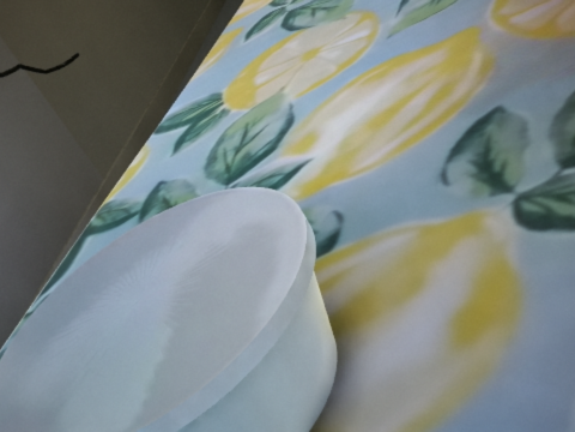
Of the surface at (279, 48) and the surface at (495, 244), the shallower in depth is the surface at (495, 244).
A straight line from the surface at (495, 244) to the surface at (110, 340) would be 3.2 inches long.
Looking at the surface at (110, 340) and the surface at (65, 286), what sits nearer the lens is the surface at (110, 340).
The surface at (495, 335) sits 5.6 inches from the camera.
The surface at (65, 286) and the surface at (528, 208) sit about 4.2 inches from each other.
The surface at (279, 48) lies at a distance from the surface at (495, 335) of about 9.2 inches.
